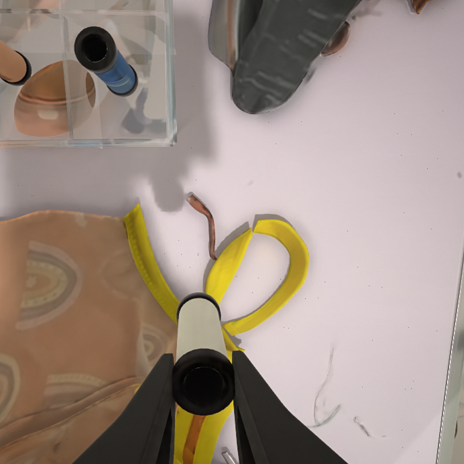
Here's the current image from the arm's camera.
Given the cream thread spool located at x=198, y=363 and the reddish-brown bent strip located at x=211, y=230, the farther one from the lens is the reddish-brown bent strip.
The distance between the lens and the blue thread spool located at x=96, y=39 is 0.16m.
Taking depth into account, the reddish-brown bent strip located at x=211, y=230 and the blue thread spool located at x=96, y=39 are 0.12m apart.
